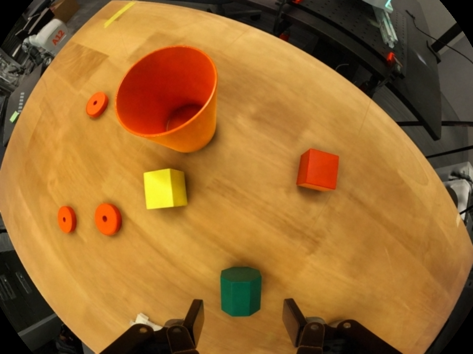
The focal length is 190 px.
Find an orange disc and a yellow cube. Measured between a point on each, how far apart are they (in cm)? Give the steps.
Orange disc: pixel (103, 218), depth ≈ 17.0 cm
Yellow cube: pixel (172, 187), depth ≈ 15.6 cm
Difference across the image ≈ 10.3 cm
Depth difference = 17.0 - 15.6 = 1.4 cm
Distance = sqrt(difference across the image^2 + depth difference^2) = sqrt(10.3^2 + 1.4^2) = 10.4 cm
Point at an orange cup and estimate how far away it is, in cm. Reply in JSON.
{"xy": [164, 89], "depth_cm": 15.3}
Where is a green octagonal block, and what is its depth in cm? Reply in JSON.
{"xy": [235, 290], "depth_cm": 13.6}
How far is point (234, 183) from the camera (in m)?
0.18
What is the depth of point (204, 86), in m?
0.15
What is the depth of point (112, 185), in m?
0.18
